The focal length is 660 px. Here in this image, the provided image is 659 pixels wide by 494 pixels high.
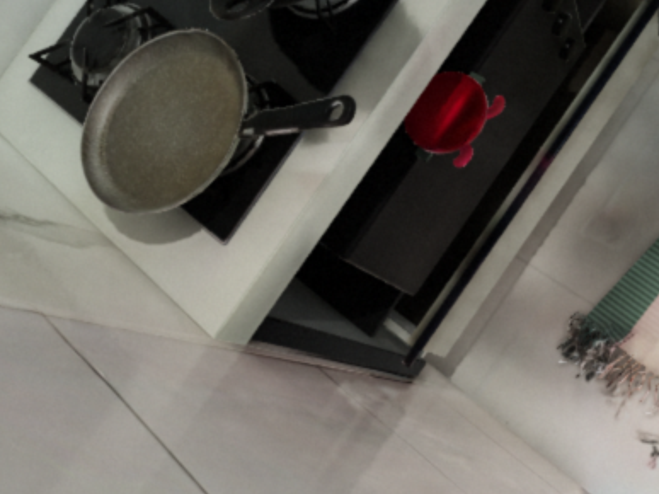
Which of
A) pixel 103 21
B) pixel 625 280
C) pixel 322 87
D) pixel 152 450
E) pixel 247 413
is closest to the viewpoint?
pixel 152 450

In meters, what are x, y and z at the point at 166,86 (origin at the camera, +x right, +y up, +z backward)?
(-0.194, 0.194, -0.811)

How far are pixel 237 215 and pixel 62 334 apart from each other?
284mm

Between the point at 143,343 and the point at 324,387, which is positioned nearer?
the point at 143,343

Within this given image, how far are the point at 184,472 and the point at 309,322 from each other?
0.513 metres

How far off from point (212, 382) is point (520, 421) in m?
1.066

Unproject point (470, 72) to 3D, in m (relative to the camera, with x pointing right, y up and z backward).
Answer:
(0.196, 0.241, -0.891)

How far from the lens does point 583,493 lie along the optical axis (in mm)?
1331

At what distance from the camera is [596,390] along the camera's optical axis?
1.443m

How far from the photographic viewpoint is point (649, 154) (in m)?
1.509

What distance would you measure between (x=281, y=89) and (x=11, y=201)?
0.315 m

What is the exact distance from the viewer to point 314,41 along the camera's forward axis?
79.2cm

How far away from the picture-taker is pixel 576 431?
1443 mm

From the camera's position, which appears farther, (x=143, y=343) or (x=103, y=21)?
(x=103, y=21)

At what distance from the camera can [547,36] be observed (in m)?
0.983

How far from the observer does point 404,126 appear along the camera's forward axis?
918 millimetres

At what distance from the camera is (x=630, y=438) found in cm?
138.9
